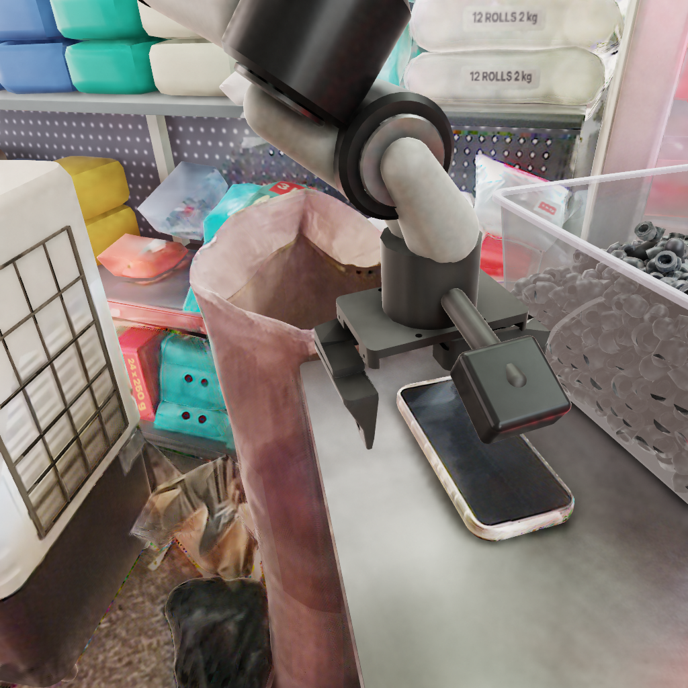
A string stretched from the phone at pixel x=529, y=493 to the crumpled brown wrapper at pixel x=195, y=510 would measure 88.4 cm.
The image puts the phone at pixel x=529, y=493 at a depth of 36.1 cm.
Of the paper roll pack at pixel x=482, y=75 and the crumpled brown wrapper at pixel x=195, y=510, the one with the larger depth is the crumpled brown wrapper.
